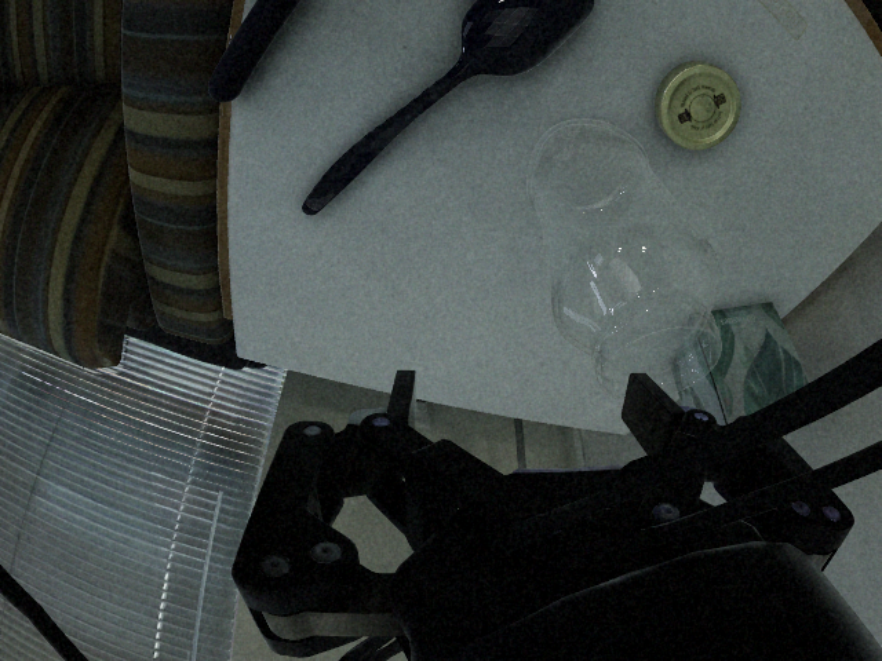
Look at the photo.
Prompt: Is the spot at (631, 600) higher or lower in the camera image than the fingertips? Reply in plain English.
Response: In the camera image, the spot at (631, 600) appears lower than the fingertips.

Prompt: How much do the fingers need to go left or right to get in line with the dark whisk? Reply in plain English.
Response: To line the gripper up with the dark whisk, it needs to move 0.125 m to the left.

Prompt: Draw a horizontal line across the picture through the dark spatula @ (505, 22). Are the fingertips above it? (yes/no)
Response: No.

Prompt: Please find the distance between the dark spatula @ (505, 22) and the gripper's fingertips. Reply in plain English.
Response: The gap from the gripper tips to the dark spatula is around 0.182 m.

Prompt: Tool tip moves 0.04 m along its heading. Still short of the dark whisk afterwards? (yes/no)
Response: yes

